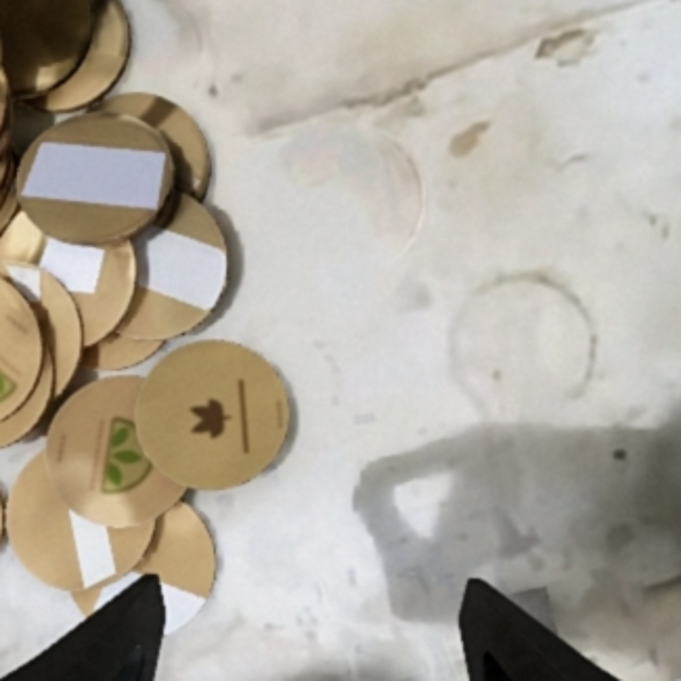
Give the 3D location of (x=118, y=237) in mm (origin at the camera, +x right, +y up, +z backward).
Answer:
(-78, 30, -168)

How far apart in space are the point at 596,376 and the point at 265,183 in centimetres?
14.3

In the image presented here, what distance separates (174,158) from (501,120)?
123 millimetres

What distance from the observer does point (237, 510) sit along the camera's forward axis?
15.8 cm

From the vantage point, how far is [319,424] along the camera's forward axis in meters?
0.170

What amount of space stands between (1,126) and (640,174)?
23.2cm

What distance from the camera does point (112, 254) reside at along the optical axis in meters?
0.172

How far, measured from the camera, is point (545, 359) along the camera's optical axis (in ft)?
0.599

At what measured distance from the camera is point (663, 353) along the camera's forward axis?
0.612ft

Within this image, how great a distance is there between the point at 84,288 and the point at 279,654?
0.151 m

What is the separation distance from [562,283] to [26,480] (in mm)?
212

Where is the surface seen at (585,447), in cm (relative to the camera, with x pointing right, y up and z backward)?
(9.0, -4.4, -17.4)

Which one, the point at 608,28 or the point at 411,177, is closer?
the point at 411,177

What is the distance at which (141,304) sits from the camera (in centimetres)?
17.2

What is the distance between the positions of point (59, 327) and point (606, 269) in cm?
20.2

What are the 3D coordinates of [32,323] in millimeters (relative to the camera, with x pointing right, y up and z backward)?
(-109, 2, -160)

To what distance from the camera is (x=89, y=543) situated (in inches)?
5.72

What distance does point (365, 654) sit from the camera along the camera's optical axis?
14.6 centimetres

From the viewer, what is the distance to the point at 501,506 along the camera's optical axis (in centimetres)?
16.6

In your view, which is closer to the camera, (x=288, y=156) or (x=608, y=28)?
(x=288, y=156)
